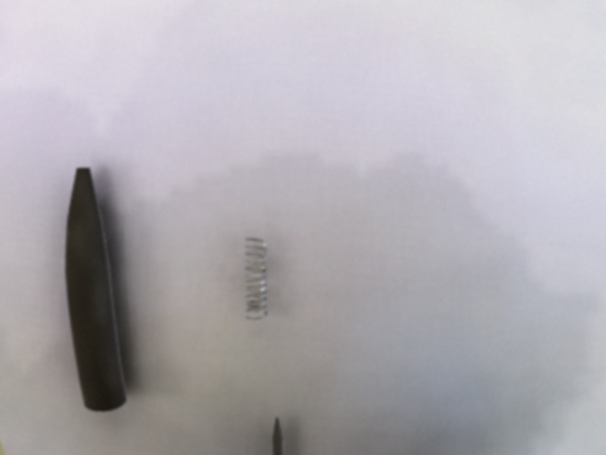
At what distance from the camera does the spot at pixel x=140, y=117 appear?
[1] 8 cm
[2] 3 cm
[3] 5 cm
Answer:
1
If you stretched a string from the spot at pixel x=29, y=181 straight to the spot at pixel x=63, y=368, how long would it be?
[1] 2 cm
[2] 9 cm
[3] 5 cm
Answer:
3
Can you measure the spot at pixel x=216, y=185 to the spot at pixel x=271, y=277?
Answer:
2 cm
